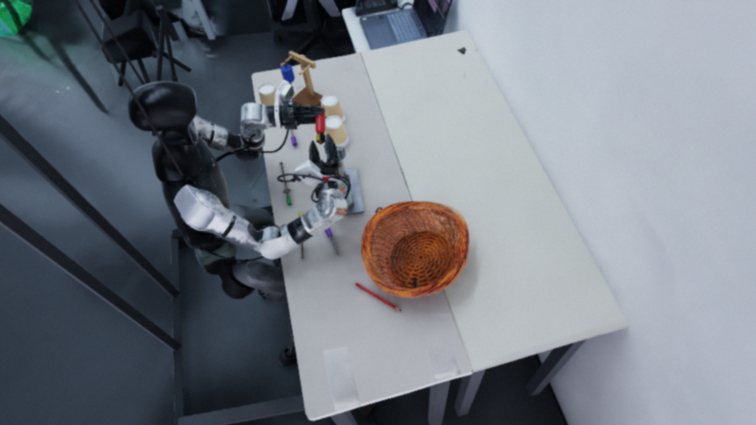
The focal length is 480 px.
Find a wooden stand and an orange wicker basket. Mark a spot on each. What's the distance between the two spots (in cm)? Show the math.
Wooden stand: at (304, 97), depth: about 158.3 cm
Orange wicker basket: at (411, 274), depth: about 122.3 cm
Offset across the image: about 66.6 cm
Depth offset = 158.3 - 122.3 = 36.0 cm
Total distance = sqrt(offset across the image^2 + depth offset^2) = sqrt(66.6^2 + 36.0^2) = 75.7 cm
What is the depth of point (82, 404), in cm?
190.0
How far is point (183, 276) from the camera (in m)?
2.171
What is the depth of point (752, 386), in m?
0.807
